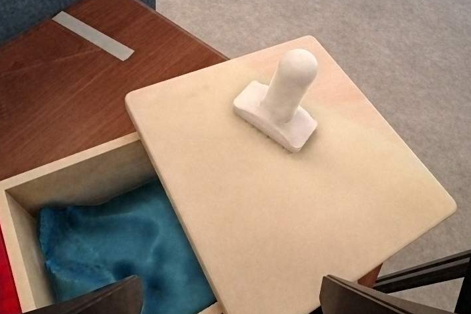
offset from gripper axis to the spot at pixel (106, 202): 3.5 inches left, 2.5 inches down
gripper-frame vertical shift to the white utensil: 0.8 inches up
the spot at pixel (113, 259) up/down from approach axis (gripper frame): 2.6 inches down
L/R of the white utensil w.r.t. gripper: right
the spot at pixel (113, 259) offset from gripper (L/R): 2.7 inches left
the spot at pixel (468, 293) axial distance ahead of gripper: 5.1 inches
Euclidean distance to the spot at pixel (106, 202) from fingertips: 6.4 inches
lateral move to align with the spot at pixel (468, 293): 8.6 inches right
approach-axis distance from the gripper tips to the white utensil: 3.8 inches
